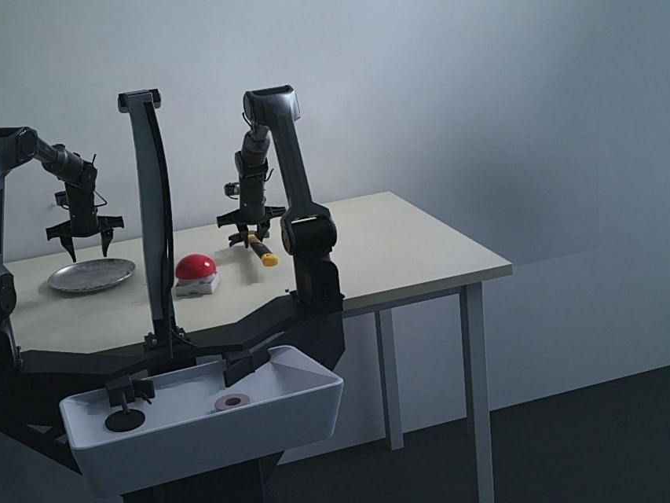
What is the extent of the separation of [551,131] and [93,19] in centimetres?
131.6

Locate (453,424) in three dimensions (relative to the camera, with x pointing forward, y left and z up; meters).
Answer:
(3.011, -0.357, -0.522)

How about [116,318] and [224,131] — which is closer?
[116,318]

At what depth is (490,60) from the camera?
108.26 inches

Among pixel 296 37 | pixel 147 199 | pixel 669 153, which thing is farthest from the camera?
pixel 669 153

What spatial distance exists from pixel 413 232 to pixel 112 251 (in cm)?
75.0

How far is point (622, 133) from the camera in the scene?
9.682 ft

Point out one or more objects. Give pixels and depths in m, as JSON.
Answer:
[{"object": "red button", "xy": [203, 280], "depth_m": 2.119}, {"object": "silver metal plate", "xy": [120, 269], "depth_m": 2.329}]

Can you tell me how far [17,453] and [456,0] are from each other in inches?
66.03

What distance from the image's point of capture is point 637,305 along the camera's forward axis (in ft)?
10.307

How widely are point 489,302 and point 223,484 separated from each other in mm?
1481

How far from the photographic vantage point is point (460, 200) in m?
2.839

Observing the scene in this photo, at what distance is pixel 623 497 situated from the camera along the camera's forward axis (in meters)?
2.571

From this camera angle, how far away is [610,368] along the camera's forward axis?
317.7cm

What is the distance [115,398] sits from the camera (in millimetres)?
1705

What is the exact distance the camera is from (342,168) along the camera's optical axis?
2697mm

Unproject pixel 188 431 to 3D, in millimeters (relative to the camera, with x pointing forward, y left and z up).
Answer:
(1488, 219, -270)

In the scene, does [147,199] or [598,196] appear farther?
[598,196]
